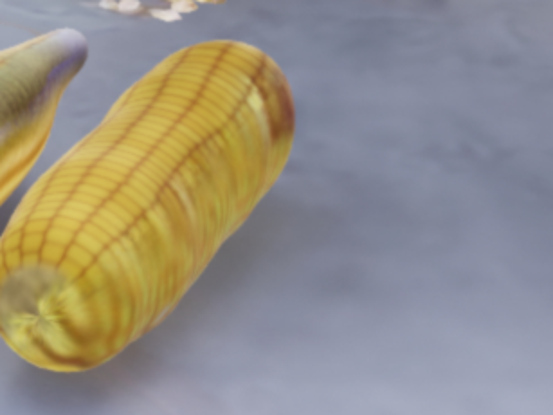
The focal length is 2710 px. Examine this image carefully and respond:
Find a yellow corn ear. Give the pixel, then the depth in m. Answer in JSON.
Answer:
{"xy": [139, 166], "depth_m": 0.719}

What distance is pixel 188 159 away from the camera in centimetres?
73.6

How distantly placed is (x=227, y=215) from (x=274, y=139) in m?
0.040

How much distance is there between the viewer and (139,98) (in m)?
0.763

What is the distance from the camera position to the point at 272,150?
781mm

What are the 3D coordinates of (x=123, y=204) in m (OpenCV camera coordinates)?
(-0.040, -0.001, 0.703)

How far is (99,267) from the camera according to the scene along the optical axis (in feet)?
2.246

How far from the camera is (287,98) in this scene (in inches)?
31.12

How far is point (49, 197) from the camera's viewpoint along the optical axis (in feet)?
2.308

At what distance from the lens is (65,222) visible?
69.0 centimetres

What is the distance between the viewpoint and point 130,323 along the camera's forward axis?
0.693 metres

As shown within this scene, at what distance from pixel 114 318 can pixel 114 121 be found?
7.9 centimetres

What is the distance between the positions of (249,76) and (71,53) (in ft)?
0.241

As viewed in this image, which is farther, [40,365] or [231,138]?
[231,138]

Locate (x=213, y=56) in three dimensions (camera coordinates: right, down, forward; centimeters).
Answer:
(-1.8, -4.4, 78.3)

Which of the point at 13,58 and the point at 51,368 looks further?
the point at 13,58

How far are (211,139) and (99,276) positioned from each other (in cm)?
8.0

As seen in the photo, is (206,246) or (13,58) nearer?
(206,246)
